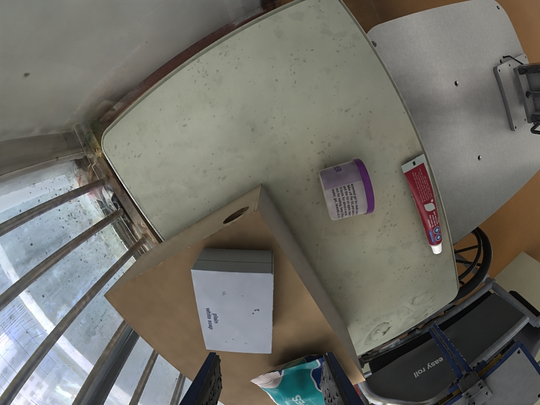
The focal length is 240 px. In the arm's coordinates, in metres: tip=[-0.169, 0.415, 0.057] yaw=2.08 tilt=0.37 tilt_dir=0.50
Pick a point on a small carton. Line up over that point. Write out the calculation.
Small carton: pixel (244, 298)
Where the gripper would land: (271, 314)
Error right in the image ≈ -0.019 m
Error up in the image ≈ 0.015 m
Image right, in the arm's axes = (cos(yaw), sin(yaw)) = (cos(2.08), sin(2.08)) = (-0.487, 0.873)
Image up, in the arm's axes = (-sin(yaw), cos(yaw)) = (-0.873, -0.487)
Move = error right × image right + error up × image up = -0.019 × (-0.487, 0.873) + 0.015 × (-0.873, -0.487) = (-0.004, -0.024) m
Goal = tip + move = (-0.169, 0.415) + (-0.004, -0.024) = (-0.173, 0.391) m
Length of the move = √((-0.004)² + (-0.024)²) = 0.024 m
Lined up to begin with (within 0.02 m)? 0.024 ≥ 0.02, so no
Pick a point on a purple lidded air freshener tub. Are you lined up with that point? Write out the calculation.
Purple lidded air freshener tub: pixel (338, 199)
Where the gripper would land: (271, 314)
Error right in the image ≈ 0.065 m
Error up in the image ≈ 0.066 m
Image right, in the arm's axes = (cos(yaw), sin(yaw)) = (cos(2.08), sin(2.08)) = (-0.487, 0.873)
Image up, in the arm's axes = (-sin(yaw), cos(yaw)) = (-0.873, -0.487)
Move = error right × image right + error up × image up = 0.065 × (-0.487, 0.873) + 0.066 × (-0.873, -0.487) = (-0.089, 0.025) m
Goal = tip + move = (-0.169, 0.415) + (-0.089, 0.025) = (-0.258, 0.440) m
Length of the move = √((-0.089)² + 0.025²) = 0.092 m
Lined up (within 0.02 m)? 0.092 ≥ 0.02, so no
